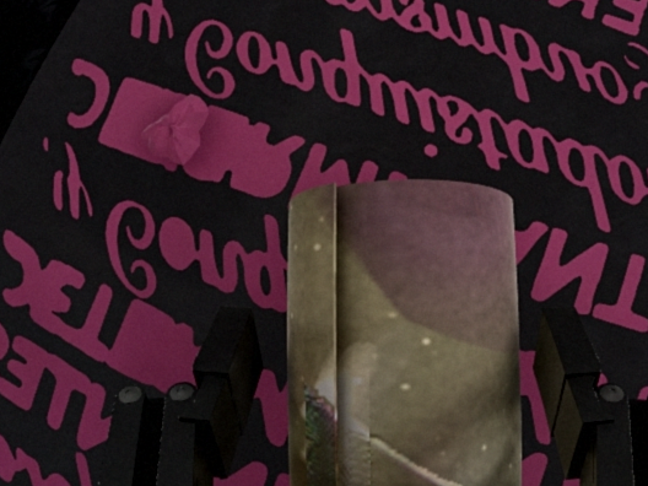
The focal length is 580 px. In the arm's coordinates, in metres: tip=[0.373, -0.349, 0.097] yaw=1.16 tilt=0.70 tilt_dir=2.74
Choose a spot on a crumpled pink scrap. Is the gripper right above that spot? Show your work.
Crumpled pink scrap: at (173, 128)
Spot straight below the gripper: (398, 347)
Gap right in the image ≈ -0.064 m
Gap up in the image ≈ 0.059 m
Image right, in the arm's axes = (cos(yaw), sin(yaw)) = (cos(1.16), sin(1.16)) = (0.399, 0.917)
Image up, in the arm's axes = (-sin(yaw), cos(yaw)) = (-0.917, 0.399)
Move = gap right × image right + gap up × image up = -0.064 × (0.399, 0.917) + 0.059 × (-0.917, 0.399) = (-0.080, -0.035) m
Target = tip + move = (0.373, -0.349) + (-0.080, -0.035) = (0.293, -0.384) m
Length of the move = √((-0.080)² + (-0.035)²) = 0.087 m
Lined up (within 0.02 m)? 0.087 ≥ 0.02, so no
